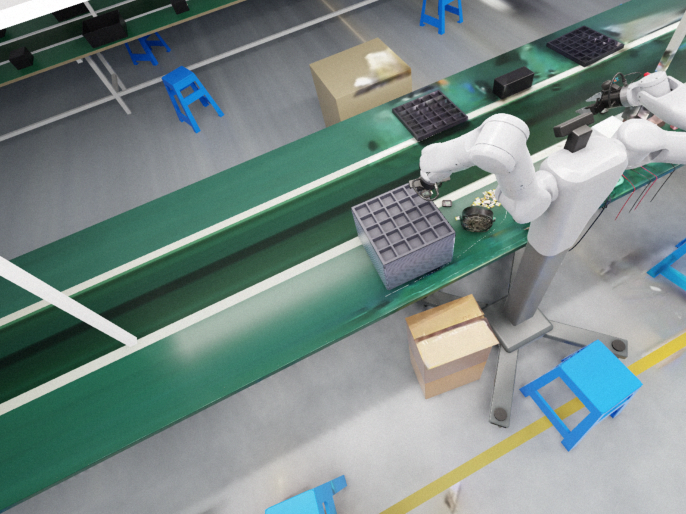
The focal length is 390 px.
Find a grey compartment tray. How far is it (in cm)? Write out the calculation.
Pixel: (412, 230)
Endpoints: (367, 238), (434, 204)
Apparent span = √((434 − 367)² + (238 − 204)²) = 75 px
Physical span ≈ 28.6 cm
Distance from the camera = focal length × physical span / apparent span = 390 × 28.6 / 75 = 148.7 cm
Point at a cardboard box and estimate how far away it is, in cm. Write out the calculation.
Pixel: (456, 326)
Endpoints: (411, 352), (489, 323)
Apparent span = √((489 − 411)² + (352 − 323)²) = 83 px
Physical span ≈ 36.8 cm
Distance from the camera = focal length × physical span / apparent span = 390 × 36.8 / 83 = 172.9 cm
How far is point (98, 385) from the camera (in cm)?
146.2
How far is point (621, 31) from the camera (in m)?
2.300
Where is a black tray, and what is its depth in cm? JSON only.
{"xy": [589, 48], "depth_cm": 221.7}
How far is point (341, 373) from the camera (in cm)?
211.9
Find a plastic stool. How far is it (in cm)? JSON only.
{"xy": [597, 367], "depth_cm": 154.7}
